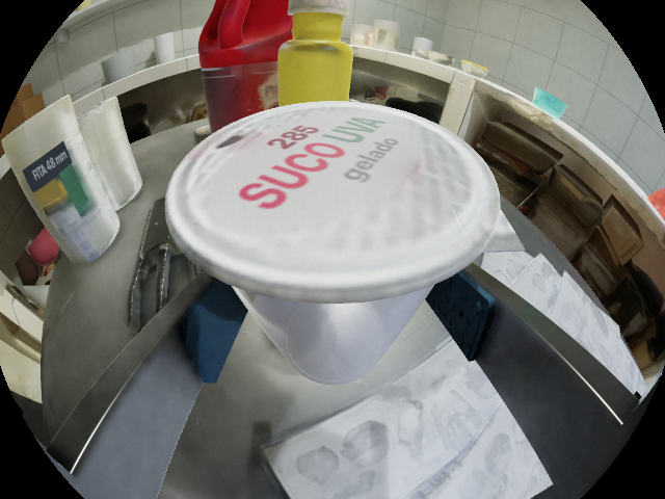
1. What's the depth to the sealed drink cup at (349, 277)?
approx. 3 centimetres
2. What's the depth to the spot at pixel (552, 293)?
approx. 20 centimetres
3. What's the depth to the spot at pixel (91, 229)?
approx. 18 centimetres
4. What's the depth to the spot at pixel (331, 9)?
approx. 10 centimetres
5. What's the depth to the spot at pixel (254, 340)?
approx. 17 centimetres
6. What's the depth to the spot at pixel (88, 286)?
approx. 17 centimetres
